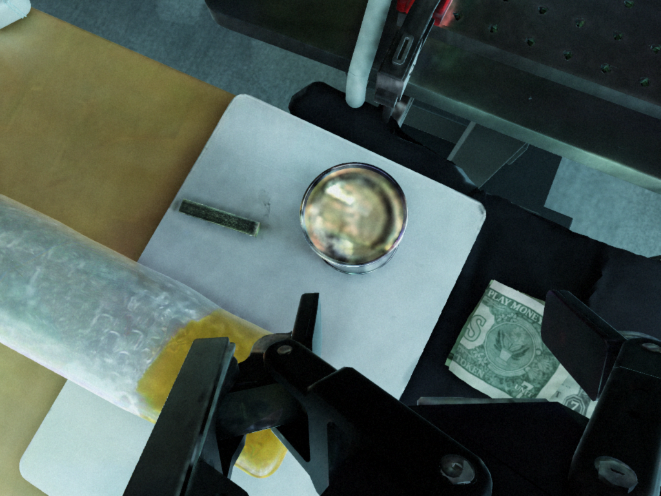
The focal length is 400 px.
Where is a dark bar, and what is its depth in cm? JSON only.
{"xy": [239, 221], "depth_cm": 27.3}
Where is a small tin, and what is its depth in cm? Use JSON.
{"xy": [354, 221], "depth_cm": 22.0}
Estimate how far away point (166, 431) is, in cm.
7.8
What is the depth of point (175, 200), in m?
0.28
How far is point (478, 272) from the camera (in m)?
0.28
